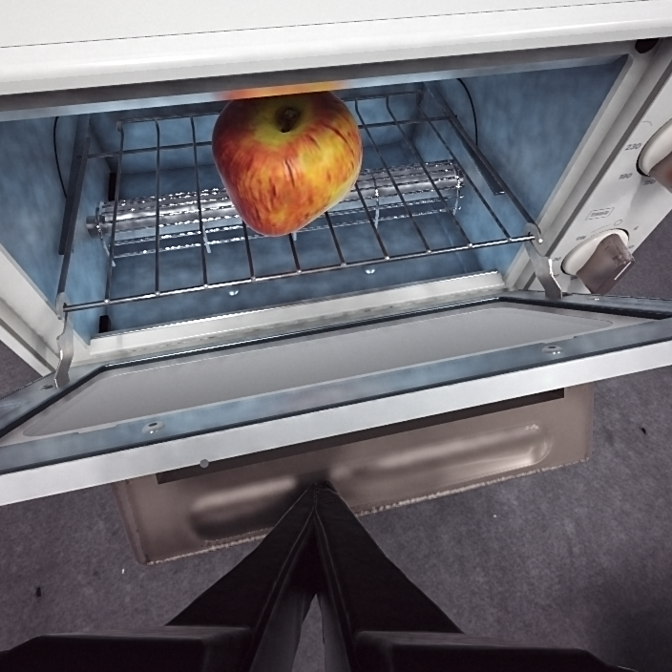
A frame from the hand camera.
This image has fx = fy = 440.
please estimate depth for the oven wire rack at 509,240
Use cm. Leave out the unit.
23.4
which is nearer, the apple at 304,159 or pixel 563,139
apple at 304,159
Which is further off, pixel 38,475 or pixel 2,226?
pixel 2,226
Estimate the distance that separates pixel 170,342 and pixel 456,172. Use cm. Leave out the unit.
22.8
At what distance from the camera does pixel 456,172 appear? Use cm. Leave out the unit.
31.5
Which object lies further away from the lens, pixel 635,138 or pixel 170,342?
pixel 170,342
